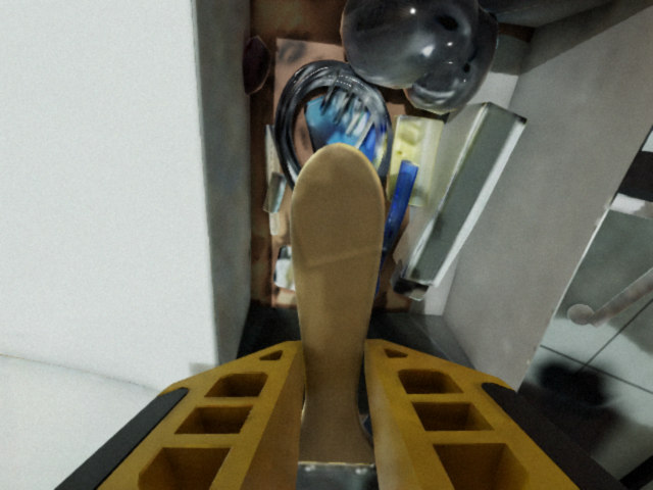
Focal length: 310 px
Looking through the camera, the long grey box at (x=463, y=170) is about 7.8 inches away.
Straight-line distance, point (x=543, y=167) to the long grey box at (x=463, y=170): 1.8 inches.
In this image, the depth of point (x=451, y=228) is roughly 8.4 inches.
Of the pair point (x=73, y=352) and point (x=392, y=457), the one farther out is point (x=73, y=352).
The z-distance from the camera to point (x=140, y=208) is 5.8 inches.
